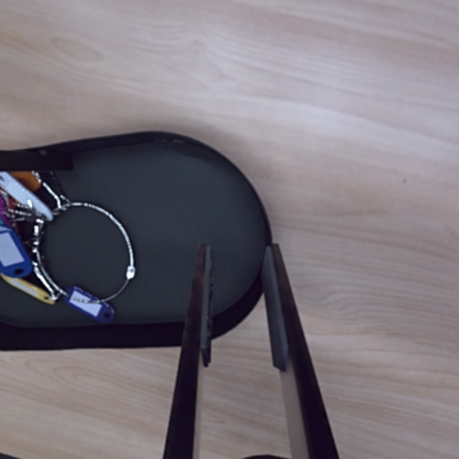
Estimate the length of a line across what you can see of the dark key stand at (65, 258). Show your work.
Actual size ~ 16.3 cm
Endpoints: (62, 141), (68, 349)
Size in the image = sqrt((68 - 62)**2 + (349 - 141)**2) = 208 px
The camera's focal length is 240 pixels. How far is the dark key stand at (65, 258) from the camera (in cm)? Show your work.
Depth = focal length * actual size / size in the image = 240 * 16.3 / 208 = 18.8 cm
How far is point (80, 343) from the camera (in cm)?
19.8
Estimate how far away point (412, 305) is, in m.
0.19
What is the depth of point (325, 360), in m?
0.21
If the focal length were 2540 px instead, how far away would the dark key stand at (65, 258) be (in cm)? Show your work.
Depth = focal length * actual size / size in the image = 2540 * 16.3 / 208 = 199.0 cm
